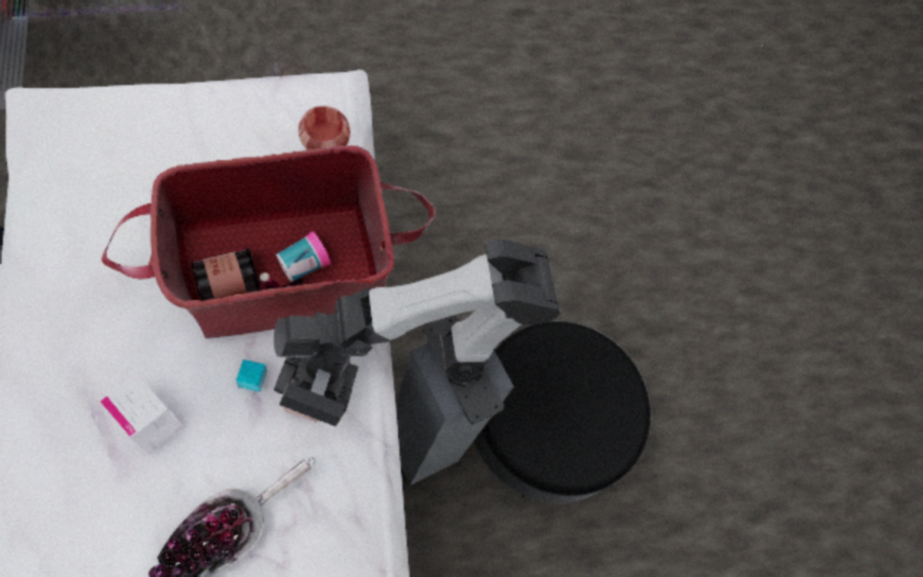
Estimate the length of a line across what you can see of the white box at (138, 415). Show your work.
True span ≈ 6.6 cm
Endpoints: (124, 428), (159, 398)
Span in the image = √((159 − 124)² + (428 − 398)²) = 46 px
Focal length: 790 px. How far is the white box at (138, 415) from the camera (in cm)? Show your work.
Distance = focal length × true span / span in the image = 790 × 6.6 / 46 = 113.3 cm
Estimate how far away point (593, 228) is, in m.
2.425
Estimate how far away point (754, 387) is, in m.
2.295
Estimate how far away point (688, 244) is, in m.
2.454
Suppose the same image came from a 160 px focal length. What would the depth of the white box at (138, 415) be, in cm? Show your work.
Distance = focal length × true span / span in the image = 160 × 6.6 / 46 = 23.0 cm
